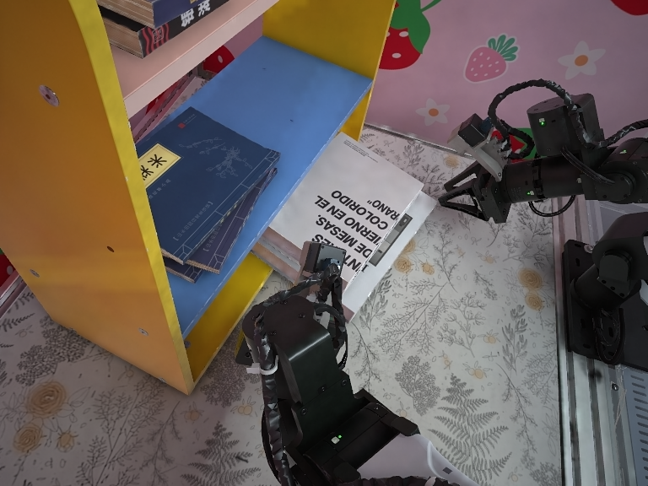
How far into the scene is the dark blue book at (203, 256), counting from the camera (centimetres)? -> 46.2 centimeters
What depth would a depth sensor at the camera report for the surface at (375, 406) (centimetres)? -> 35.2 centimeters
Kindly provide the distance between the dark blue book at (203, 256) and the surface at (375, 406). In centimetres, please. -> 22.3 centimeters
what depth is the surface at (299, 34) at
In centimetres, please. -> 71.1 centimeters
Can you tell how far the surface at (77, 149) is from the camera (centimetres)? -> 24.9 centimeters
the depth at the surface at (542, 150) (centimetres)? -> 59.3 centimeters
Give me the range from the camera to the surface at (452, 387). In centimetres, please. -> 59.0 centimeters
